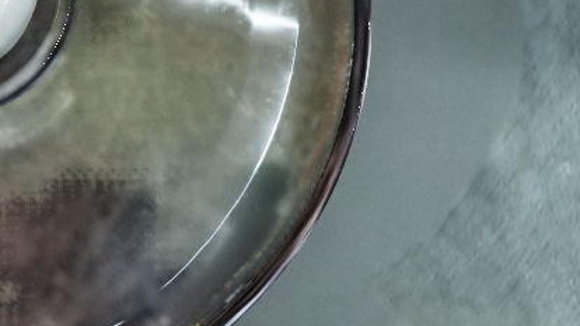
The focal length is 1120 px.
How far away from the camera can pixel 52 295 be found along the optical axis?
14.2cm

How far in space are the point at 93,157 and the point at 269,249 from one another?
27 mm

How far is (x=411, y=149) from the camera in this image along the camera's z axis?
8.64 inches

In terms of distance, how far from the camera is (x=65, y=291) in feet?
0.467

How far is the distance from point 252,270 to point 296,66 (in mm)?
28

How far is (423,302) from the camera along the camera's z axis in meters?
0.217

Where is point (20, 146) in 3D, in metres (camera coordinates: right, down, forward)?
(-0.034, -0.002, 0.142)

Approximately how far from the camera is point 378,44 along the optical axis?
22.1 centimetres

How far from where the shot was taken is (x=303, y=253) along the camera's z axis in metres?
0.216

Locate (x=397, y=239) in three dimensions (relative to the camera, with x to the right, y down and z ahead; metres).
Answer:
(0.021, 0.015, 0.218)

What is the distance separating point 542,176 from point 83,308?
111 mm

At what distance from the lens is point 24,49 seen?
14.2 centimetres

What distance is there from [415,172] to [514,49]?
32 millimetres

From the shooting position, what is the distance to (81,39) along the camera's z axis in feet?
0.472

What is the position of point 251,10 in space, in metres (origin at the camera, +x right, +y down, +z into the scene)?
(-0.005, -0.020, 0.148)

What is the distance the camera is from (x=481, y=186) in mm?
220
